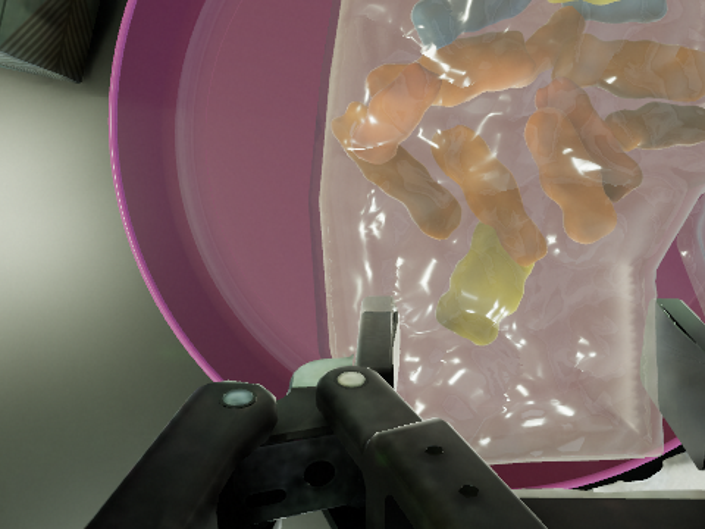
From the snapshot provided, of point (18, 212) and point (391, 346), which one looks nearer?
point (391, 346)

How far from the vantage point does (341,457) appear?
12.0 centimetres

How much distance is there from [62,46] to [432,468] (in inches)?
6.06

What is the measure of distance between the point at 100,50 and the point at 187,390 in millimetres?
98

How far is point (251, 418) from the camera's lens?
0.369 ft

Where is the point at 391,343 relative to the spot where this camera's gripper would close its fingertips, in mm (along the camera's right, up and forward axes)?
(-32, 0, -31)

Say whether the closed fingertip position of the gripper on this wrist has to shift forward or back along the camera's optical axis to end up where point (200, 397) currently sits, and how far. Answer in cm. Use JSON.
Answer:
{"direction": "back", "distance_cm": 5.4}

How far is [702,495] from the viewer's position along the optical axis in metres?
0.10

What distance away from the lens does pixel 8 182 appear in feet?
0.68

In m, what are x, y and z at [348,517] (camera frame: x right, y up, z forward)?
(-0.001, -0.043, 0.124)

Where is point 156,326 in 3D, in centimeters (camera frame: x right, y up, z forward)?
(-5.4, -1.7, 20.4)

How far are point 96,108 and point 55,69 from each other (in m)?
0.02

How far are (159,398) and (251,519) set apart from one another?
93 millimetres

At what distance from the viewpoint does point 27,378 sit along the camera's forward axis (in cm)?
20.6

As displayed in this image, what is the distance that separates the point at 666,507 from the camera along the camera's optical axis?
0.311 ft

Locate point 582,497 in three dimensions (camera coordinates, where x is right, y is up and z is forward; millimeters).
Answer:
(32, -32, 98)

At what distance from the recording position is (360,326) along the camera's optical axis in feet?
0.49

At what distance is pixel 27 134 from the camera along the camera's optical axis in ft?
0.68

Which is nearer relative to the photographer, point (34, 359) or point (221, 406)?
point (221, 406)

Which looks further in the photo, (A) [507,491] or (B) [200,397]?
(B) [200,397]

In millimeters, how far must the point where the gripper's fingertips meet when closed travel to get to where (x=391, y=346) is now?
45

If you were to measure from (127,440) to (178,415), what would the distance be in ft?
0.33

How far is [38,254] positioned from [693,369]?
0.558 ft

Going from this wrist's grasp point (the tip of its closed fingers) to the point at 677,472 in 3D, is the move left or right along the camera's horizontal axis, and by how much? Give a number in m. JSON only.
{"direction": "right", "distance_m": 0.045}

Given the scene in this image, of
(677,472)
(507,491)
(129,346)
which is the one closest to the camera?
(507,491)

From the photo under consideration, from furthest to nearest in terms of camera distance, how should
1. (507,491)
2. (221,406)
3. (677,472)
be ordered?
1. (677,472)
2. (221,406)
3. (507,491)

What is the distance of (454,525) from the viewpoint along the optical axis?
0.268 feet
